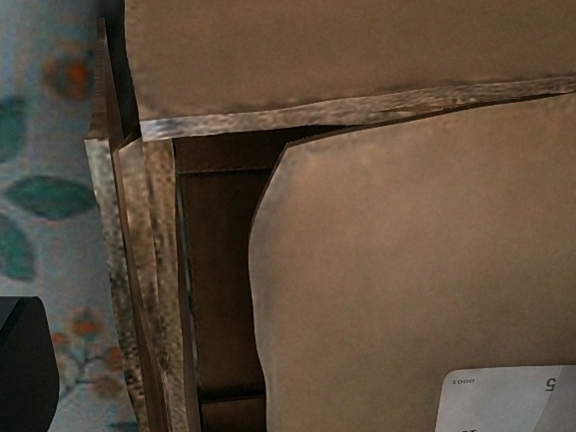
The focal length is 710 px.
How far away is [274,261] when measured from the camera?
20.8 cm

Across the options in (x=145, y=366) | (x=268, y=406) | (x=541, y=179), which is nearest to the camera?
(x=541, y=179)

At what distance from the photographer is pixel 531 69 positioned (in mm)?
199

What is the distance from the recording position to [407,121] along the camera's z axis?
0.197 m

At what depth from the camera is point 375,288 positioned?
222mm

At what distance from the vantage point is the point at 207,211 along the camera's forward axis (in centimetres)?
38.5

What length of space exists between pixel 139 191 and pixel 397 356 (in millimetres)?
101

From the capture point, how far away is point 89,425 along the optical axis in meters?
0.452

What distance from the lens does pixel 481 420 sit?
255mm

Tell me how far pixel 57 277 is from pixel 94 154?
0.225 m

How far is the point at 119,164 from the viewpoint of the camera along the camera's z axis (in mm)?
195

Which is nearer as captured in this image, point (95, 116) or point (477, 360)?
point (95, 116)

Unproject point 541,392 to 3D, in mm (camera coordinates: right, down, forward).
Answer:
(90, 63, 251)

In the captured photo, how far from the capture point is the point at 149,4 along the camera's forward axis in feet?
0.651

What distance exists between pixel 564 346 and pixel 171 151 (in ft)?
0.490

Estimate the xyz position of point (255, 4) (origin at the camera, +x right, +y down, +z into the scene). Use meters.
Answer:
(-0.009, -0.060, 0.203)

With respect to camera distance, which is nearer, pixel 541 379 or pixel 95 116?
pixel 95 116

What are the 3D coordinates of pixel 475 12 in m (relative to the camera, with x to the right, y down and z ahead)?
(0.055, -0.060, 0.210)

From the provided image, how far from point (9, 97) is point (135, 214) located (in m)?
0.179

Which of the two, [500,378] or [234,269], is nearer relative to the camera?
[500,378]

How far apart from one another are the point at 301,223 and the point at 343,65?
0.046m

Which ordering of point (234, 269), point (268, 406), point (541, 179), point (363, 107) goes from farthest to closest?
point (234, 269), point (268, 406), point (541, 179), point (363, 107)
